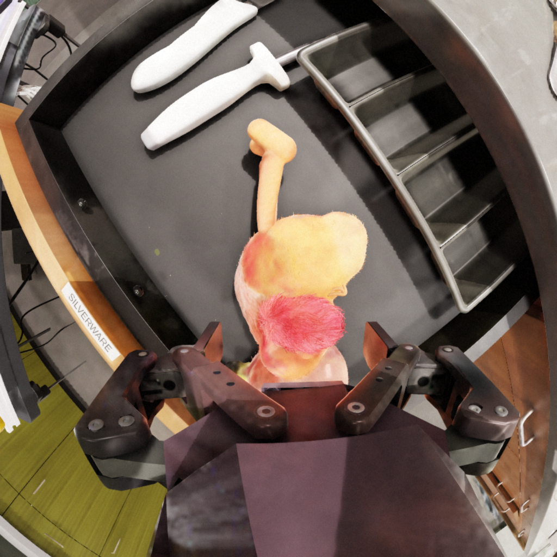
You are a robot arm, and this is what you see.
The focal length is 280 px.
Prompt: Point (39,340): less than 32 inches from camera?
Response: Nope.

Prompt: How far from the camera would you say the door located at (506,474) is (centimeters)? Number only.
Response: 50.7

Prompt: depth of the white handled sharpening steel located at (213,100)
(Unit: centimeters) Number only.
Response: 18.4

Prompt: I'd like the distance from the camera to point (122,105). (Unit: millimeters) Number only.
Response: 201

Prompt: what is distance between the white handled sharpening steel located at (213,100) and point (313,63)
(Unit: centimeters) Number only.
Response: 8.6

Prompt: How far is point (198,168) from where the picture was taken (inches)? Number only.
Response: 8.5

